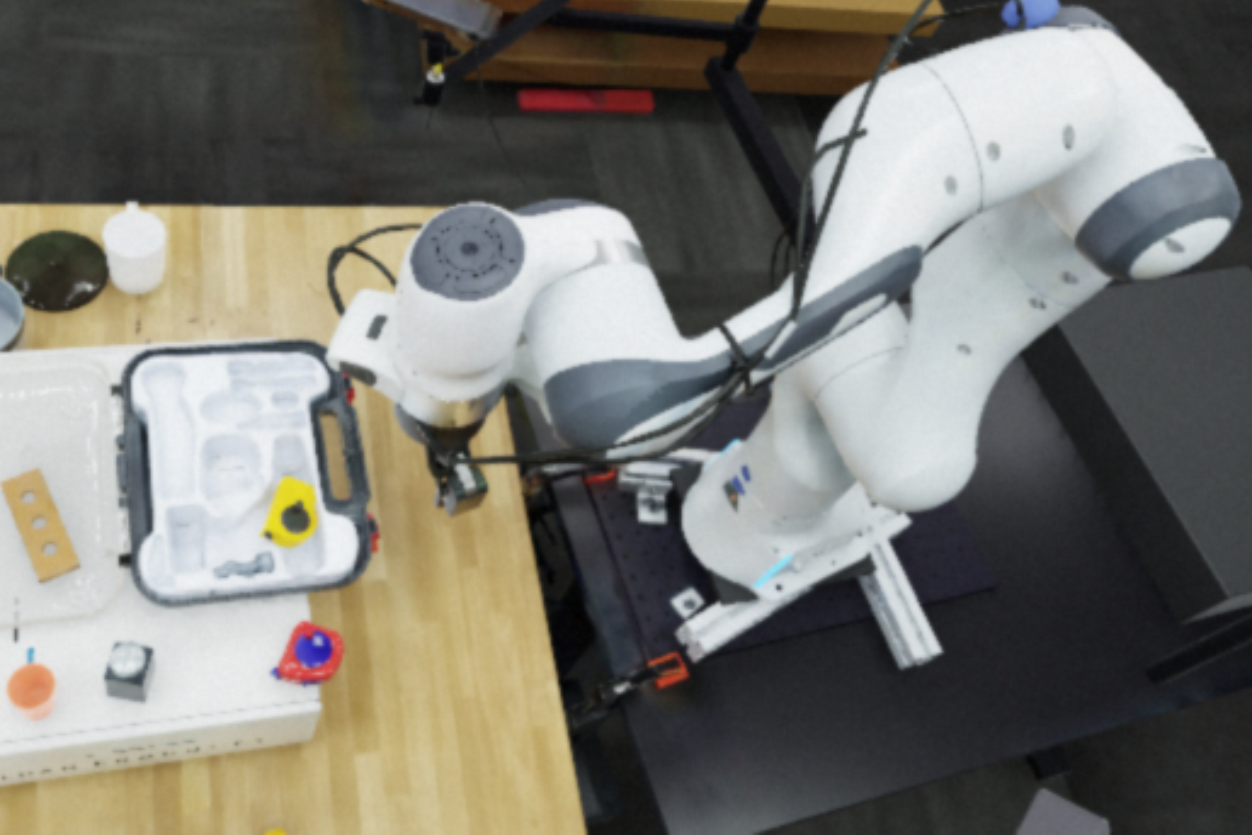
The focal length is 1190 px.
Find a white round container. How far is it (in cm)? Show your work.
Location: (139, 273)
Edges: (133, 202), (133, 293)
Apparent span = 293 - 202 = 91 px
Actual span ~ 11.3 cm
Distance = focal length * actual span / apparent span = 1190 * 11.3 / 91 = 147.8 cm
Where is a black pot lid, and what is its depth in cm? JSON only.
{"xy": [66, 285], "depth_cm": 145.8}
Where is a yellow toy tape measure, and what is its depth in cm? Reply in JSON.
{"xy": [289, 530], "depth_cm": 118.1}
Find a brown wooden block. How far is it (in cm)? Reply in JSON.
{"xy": [44, 566], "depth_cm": 113.8}
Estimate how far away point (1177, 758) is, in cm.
221.5
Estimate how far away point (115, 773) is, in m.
1.17
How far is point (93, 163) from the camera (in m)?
2.51
